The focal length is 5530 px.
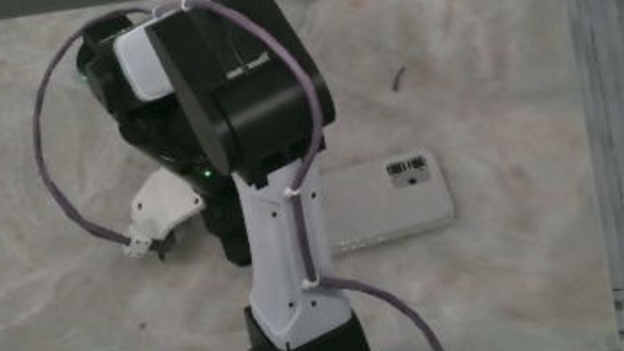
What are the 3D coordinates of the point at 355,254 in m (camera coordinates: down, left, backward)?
(0.063, -0.035, -4.407)

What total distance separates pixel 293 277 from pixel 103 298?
34.0 centimetres

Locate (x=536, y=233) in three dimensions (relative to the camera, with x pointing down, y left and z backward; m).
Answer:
(0.046, -0.179, -4.406)

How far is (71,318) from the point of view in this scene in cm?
439.1

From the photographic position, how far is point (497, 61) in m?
4.518

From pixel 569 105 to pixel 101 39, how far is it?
0.417 metres

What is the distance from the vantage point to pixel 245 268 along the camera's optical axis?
4.407 meters

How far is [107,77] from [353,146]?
0.330 metres

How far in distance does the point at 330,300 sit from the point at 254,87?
229mm

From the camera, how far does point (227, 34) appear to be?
399.5cm

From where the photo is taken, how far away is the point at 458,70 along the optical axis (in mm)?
4515

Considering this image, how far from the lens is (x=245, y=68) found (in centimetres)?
398.9

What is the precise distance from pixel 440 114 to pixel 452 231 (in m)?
0.120

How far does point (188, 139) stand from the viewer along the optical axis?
168.14 inches

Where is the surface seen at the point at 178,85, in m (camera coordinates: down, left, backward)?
(-0.065, 0.097, -4.000)

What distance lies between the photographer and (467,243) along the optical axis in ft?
14.451

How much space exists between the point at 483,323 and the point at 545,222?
110 mm

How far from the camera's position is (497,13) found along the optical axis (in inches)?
179.09
